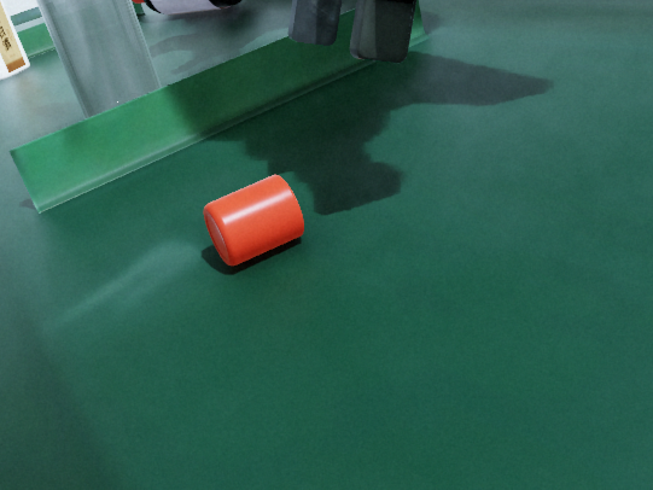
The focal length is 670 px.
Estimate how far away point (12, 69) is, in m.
0.886
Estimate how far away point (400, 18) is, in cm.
24.6
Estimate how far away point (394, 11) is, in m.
0.244
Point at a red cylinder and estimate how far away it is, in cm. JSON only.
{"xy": [248, 233], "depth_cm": 27.4}
